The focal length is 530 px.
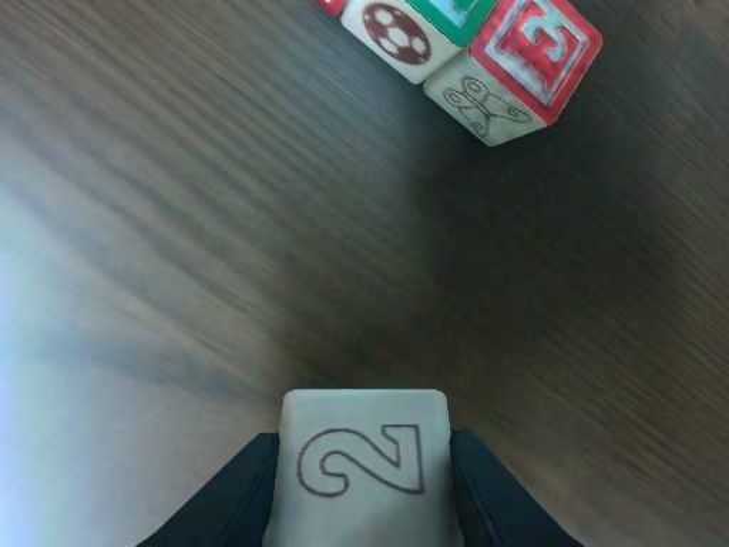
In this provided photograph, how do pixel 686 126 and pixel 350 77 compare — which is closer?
pixel 350 77

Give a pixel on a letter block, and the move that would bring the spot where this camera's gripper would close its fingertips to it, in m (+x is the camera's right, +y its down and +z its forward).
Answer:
(504, 69), offset (0.035, -0.085, 0.036)

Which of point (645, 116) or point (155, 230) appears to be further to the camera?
point (645, 116)

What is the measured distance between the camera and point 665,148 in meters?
0.185

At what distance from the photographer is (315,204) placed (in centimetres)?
15.0

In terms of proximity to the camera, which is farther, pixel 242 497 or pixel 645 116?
pixel 645 116

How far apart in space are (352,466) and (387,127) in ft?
0.338

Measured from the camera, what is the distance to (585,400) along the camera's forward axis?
0.587ft

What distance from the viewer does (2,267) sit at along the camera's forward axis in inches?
5.05

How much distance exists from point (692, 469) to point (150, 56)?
22.6cm

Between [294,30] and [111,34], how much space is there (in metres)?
0.047

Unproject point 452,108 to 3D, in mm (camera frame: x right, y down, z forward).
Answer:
(26, -49, 157)

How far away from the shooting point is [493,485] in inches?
2.83

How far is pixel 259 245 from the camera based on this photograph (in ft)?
0.478

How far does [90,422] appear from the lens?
0.135 m

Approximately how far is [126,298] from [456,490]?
0.099 meters

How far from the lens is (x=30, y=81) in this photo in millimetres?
129

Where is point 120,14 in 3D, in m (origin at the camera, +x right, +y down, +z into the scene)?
(-0.062, -0.066, 0.134)
